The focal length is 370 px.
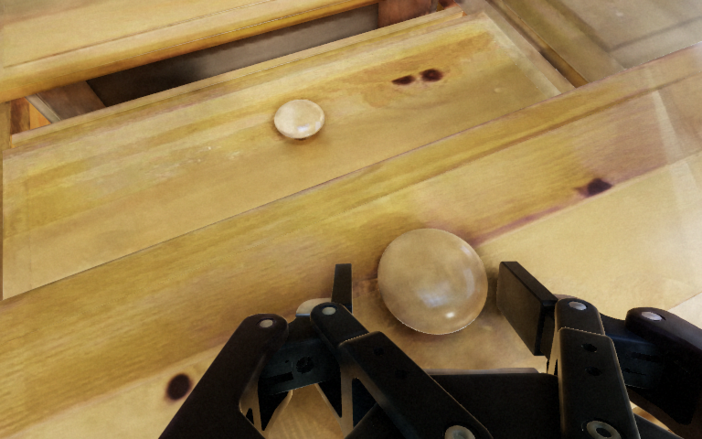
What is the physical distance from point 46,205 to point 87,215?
3.9cm

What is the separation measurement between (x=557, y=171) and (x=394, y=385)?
16.8 centimetres

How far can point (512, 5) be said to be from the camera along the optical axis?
471 mm

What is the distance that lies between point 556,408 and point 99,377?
0.166 meters

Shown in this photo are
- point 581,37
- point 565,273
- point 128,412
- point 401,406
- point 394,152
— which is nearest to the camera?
point 401,406

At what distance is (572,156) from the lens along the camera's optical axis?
0.202 metres

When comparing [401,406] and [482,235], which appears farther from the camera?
[482,235]

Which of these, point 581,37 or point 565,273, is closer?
point 565,273

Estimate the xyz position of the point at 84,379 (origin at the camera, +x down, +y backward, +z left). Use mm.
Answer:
(65, -151, 109)

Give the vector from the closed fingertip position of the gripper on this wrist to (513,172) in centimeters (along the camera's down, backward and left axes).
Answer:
(-5.2, -3.1, -5.5)

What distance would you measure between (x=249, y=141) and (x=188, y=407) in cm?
29.6

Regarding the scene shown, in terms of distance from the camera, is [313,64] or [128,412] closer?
[128,412]

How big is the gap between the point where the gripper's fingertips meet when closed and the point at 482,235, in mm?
39

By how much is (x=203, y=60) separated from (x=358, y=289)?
547mm

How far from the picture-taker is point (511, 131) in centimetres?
21.6

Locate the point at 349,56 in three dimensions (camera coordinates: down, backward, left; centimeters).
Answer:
(-17.9, -40.5, 0.2)

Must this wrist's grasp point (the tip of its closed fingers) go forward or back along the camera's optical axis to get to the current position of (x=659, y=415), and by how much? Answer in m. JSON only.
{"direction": "back", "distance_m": 0.063}

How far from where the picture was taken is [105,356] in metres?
0.155

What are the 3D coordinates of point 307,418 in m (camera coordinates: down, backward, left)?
(0.077, -0.144, 0.017)

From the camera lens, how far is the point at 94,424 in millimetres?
144

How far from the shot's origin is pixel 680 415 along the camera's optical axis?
0.332 feet

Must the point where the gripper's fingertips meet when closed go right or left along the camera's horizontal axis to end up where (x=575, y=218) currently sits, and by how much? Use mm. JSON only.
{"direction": "right", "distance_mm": 80}

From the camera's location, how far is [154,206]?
31.3 cm

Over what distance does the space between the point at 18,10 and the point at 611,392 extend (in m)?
0.576

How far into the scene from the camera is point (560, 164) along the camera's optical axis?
200 millimetres

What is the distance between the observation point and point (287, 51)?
0.622m

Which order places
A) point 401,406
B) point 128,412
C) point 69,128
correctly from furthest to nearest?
point 69,128
point 128,412
point 401,406
